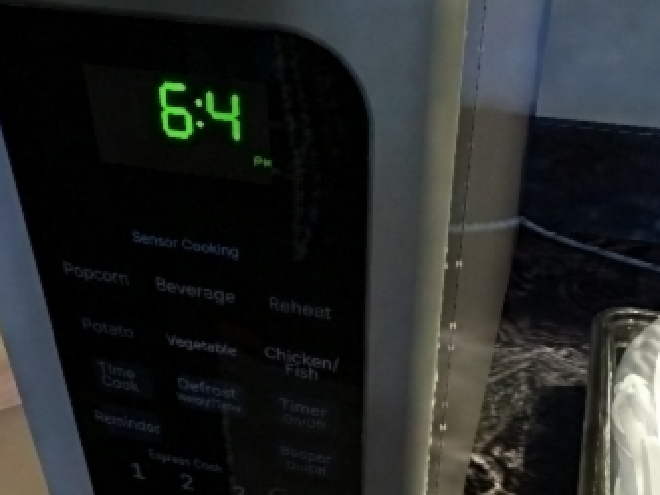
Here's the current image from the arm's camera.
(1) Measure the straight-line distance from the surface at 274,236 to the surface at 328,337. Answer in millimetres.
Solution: 27 millimeters
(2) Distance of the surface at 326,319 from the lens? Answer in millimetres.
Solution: 167 millimeters
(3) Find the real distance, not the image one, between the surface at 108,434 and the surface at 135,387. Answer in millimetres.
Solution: 23 millimeters
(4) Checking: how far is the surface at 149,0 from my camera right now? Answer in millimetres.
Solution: 143 millimeters
